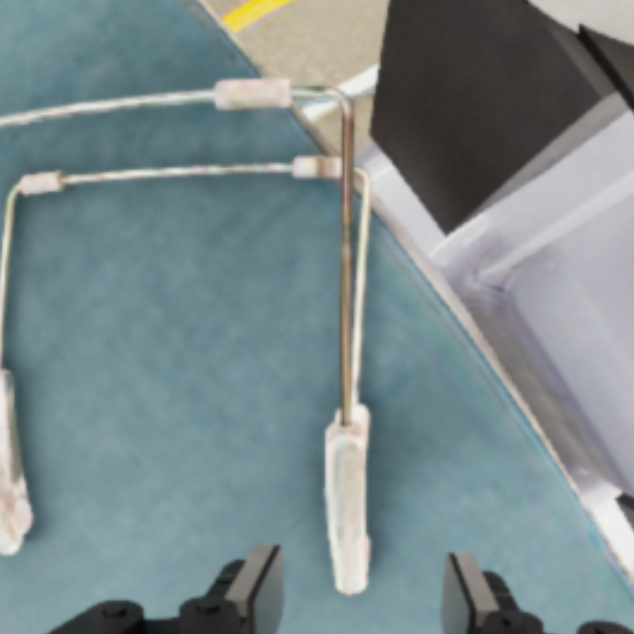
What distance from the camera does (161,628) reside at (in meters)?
0.102

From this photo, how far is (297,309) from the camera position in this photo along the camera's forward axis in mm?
218

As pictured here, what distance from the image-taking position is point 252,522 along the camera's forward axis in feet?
0.710

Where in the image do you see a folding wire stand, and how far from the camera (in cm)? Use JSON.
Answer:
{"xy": [348, 525], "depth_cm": 18.6}

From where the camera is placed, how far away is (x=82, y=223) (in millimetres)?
223

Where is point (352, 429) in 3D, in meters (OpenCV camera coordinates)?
(0.011, 0.035, 0.175)

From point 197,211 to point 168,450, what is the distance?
0.093 m

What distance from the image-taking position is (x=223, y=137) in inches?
8.72

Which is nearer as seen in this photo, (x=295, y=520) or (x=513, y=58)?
(x=295, y=520)

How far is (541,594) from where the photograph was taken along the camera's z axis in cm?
21.0

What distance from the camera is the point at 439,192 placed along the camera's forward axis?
523 millimetres

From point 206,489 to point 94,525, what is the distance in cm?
5.4

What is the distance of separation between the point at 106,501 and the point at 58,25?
0.691ft

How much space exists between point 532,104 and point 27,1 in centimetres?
25.3

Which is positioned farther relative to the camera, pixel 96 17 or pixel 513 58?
pixel 513 58

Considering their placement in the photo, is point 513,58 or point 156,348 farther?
point 513,58

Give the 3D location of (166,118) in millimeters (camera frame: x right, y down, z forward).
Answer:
(-62, -82, 223)

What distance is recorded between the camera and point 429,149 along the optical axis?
1.538ft
